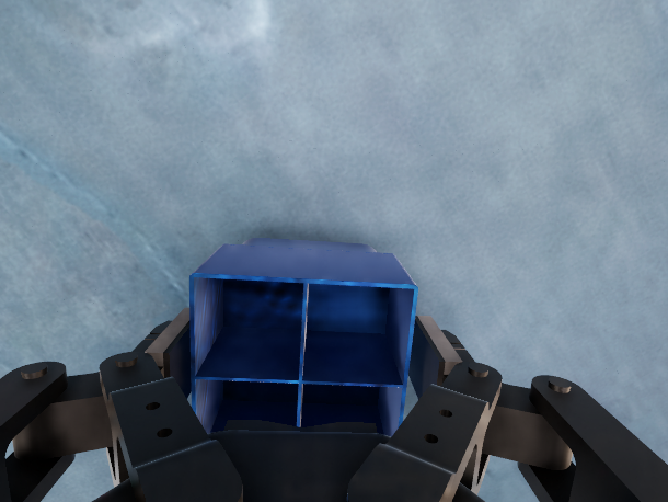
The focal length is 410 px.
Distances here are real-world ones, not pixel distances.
How long would a straight line from point x=117, y=139 to point x=42, y=37 be?
Answer: 0.042 m
Point x=117, y=139 is how far from the camera?
Answer: 0.161 m
distance camera point x=21, y=283
Answer: 0.173 m
Judging from the image, how far is point x=449, y=216 from point x=118, y=57?
Answer: 0.141 m
distance from camera to point x=162, y=84?
Answer: 0.157 m
Give me the depth of point x=118, y=57.
Answer: 0.154 m
What's the camera's distance to point x=349, y=208?
Answer: 0.170 m
